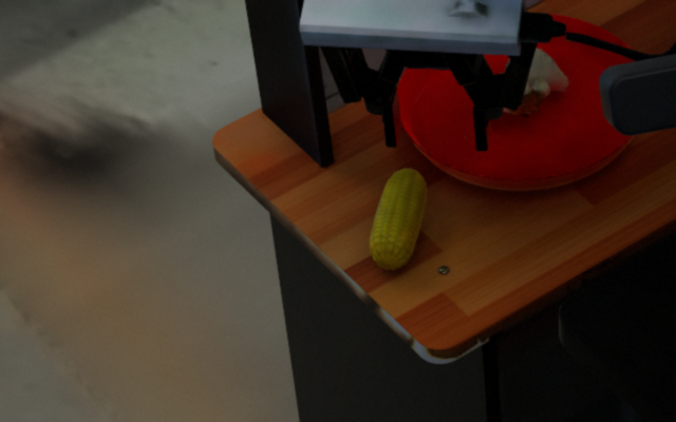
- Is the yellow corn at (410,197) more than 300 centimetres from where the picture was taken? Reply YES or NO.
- NO
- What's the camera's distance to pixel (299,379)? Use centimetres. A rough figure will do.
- approx. 217 centimetres
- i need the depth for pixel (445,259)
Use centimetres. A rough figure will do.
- approx. 184 centimetres
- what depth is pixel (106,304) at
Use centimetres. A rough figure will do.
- approx. 265 centimetres
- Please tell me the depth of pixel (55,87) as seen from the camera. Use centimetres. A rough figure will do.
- approx. 290 centimetres
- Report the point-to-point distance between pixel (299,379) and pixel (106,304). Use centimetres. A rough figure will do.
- approx. 53 centimetres
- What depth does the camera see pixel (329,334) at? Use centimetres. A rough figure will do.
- approx. 206 centimetres
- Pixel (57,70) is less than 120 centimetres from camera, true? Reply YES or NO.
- NO
